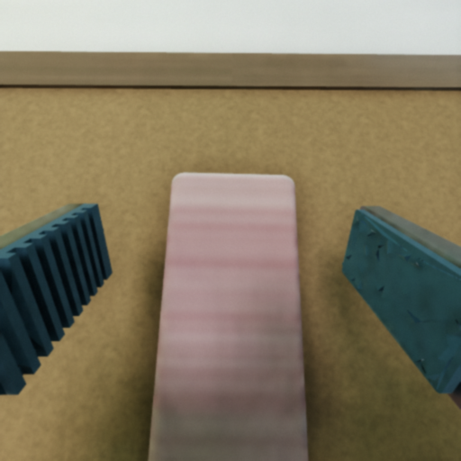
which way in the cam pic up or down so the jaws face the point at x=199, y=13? Up, as the camera sees it.
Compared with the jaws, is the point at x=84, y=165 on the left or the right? Left, that's it.
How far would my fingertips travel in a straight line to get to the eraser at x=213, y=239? Close to 0.8 inches.
